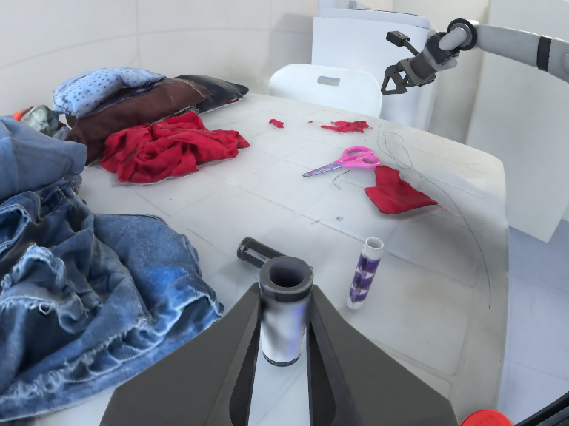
> What distance is the crumpled red shirt at <180, 137> from the camera at? Use millimeters.
Approximately 359 millimeters
> What's the depth of the purple thread spool at <373, 257> in this frame? Use millimeters.
Approximately 156 millimeters
> Estimate how far from the lens the dotted light blue garment at <87, 85> is. Use millimeters.
Approximately 346 millimeters
